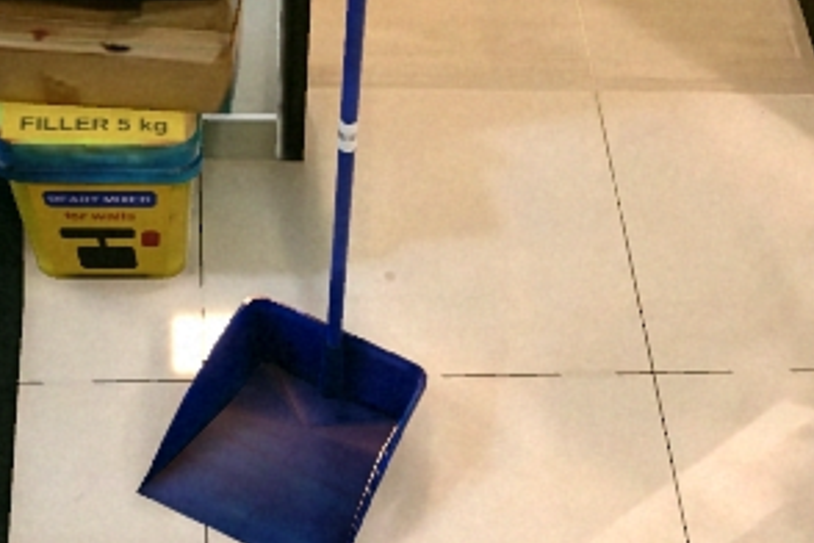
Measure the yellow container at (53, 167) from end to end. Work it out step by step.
Physical size ≈ 21.6 cm
Edge pixels: (11, 191), (190, 191)
Size in the image = 190 − 11 = 179 px
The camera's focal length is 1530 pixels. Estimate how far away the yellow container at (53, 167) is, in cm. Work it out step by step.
Depth = focal length × physical size ÷ size in the image = 1530 × 21.6 ÷ 179 = 184.6 cm
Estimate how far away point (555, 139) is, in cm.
227.2
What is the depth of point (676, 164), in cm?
227.4
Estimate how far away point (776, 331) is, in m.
2.13
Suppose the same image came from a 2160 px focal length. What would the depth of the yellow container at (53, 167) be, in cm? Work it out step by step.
Depth = focal length × physical size ÷ size in the image = 2160 × 21.6 ÷ 179 = 260.6 cm
